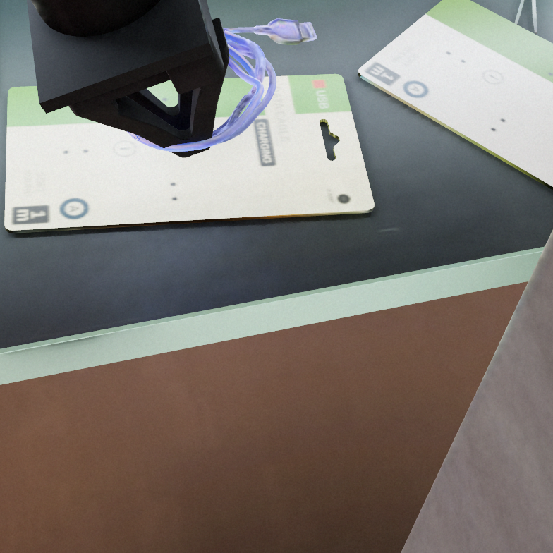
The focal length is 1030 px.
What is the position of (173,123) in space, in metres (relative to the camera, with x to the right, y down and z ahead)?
(-0.047, -0.070, 0.471)

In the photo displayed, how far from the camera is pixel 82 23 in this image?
374mm

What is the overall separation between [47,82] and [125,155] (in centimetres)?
15.3

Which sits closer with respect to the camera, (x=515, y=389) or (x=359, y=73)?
(x=515, y=389)

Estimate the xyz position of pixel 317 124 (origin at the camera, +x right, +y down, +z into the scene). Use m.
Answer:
(0.022, -0.081, 0.551)

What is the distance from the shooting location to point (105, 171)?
51.7 centimetres

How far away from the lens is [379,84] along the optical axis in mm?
576

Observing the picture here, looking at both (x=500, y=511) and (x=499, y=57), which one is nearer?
(x=500, y=511)

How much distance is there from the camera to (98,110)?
0.410m

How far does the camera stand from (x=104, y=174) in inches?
20.29

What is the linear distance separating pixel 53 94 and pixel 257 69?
15.0cm

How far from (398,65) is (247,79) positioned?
4.93 inches

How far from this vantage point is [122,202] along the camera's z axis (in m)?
0.505

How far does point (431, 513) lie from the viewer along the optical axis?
1.319ft

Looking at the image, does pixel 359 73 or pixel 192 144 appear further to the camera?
pixel 359 73

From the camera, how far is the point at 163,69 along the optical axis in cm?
36.8

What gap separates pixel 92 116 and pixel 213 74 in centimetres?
5.9

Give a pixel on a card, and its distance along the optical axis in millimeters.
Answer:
(532, 130), 563 millimeters
